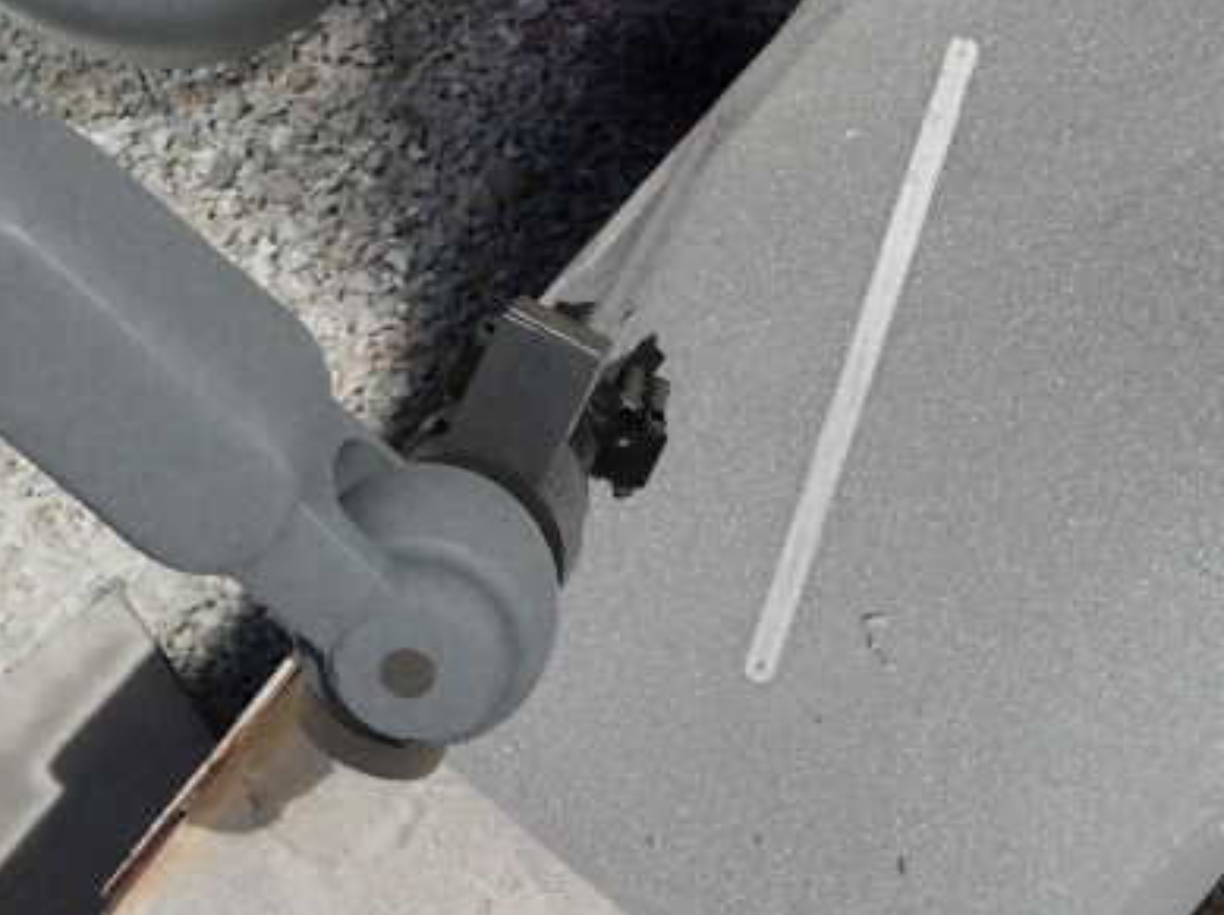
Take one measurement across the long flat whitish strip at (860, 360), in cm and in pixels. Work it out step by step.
Actual span ≈ 30.7 cm
Opposite edges: (755, 681), (967, 38)
Span in the image = √((967 − 755)² + (681 − 38)²) = 677 px
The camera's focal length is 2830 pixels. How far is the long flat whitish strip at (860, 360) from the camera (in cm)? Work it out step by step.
Depth = focal length × actual span ÷ span in the image = 2830 × 30.7 ÷ 677 = 128.3 cm
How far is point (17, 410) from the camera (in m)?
0.934
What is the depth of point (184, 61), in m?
2.228
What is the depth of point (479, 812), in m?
1.259
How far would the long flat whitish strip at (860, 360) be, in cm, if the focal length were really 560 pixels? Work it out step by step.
Depth = focal length × actual span ÷ span in the image = 560 × 30.7 ÷ 677 = 25.4 cm
